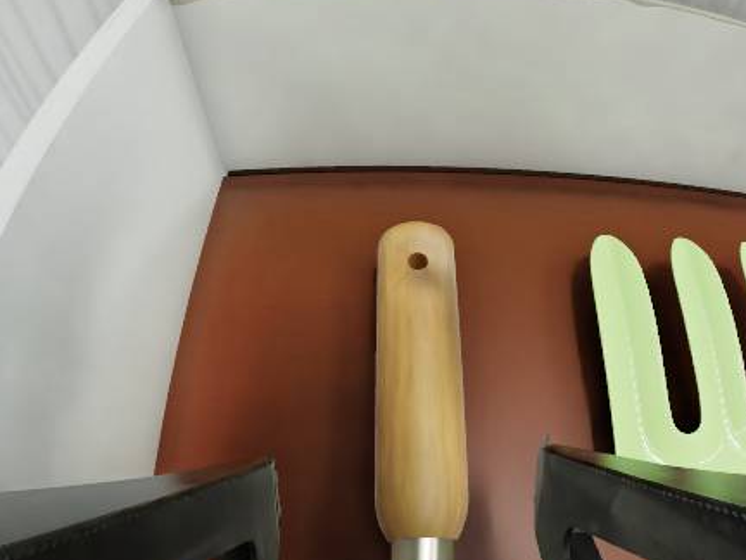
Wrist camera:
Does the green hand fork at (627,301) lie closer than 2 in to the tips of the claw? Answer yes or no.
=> no
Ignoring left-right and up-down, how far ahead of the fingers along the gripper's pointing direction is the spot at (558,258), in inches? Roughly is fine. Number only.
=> 3
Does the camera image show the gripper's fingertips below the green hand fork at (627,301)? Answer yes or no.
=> yes
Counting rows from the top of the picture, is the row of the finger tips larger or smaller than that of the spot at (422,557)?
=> smaller
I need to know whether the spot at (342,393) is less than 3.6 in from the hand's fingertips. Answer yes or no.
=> yes
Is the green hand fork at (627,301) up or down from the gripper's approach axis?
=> up
